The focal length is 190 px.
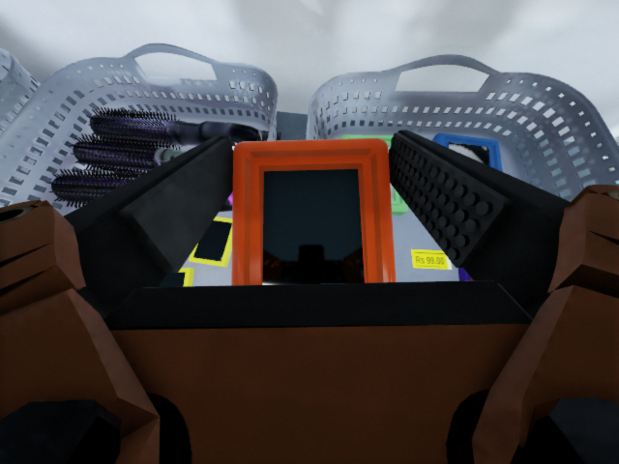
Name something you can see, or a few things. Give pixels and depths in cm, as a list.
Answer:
- grey basket [390,82]: 19.7 cm
- black hairbrush [89,186]: 19.7 cm

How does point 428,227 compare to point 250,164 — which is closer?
point 428,227

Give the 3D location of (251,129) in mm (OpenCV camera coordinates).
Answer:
(-68, -122, 221)

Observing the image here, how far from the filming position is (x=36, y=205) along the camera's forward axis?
1.21 inches

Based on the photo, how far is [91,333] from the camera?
1.5 cm

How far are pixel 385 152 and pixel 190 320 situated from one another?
0.308 ft

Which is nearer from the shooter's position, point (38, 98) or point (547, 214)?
point (547, 214)

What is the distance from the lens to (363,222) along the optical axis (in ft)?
0.285

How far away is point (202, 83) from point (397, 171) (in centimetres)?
26.4

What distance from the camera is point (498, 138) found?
0.232m

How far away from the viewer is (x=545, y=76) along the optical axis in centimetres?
18.2

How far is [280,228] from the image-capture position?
0.087 meters

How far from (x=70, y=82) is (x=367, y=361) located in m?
0.389

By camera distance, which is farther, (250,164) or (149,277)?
(250,164)

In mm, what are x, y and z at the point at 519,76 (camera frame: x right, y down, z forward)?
(210, -155, 186)

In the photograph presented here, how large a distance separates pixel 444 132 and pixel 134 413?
32.6cm

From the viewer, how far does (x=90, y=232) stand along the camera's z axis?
0.034m

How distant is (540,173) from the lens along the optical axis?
0.658 feet
